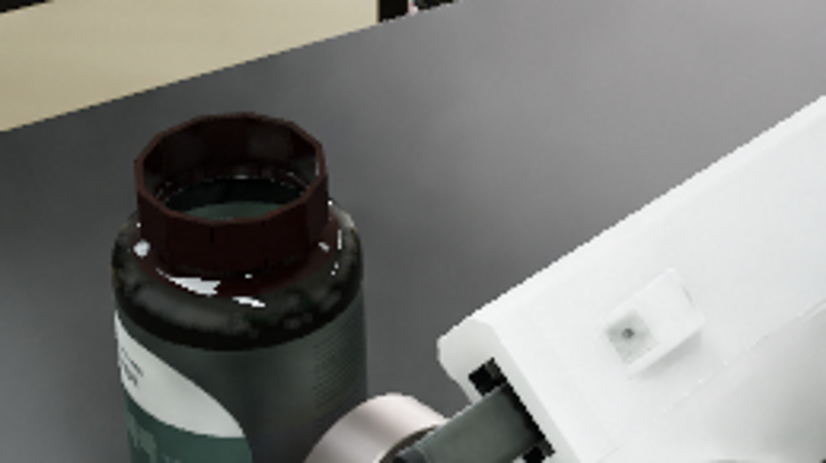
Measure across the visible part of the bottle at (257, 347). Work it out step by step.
True size: about 6.3 cm
Edge pixels: (118, 355), (366, 341)
Apparent size = sqrt((366 - 118)^2 + (355 - 341)^2) = 248 px
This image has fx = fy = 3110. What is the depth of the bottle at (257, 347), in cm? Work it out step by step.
Depth = focal length * true size / apparent size = 3110 * 6.3 / 248 = 79.0 cm
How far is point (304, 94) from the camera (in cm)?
99.4
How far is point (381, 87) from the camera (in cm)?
99.5
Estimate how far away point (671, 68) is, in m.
0.996
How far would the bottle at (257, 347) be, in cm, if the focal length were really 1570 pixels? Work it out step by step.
Depth = focal length * true size / apparent size = 1570 * 6.3 / 248 = 39.9 cm
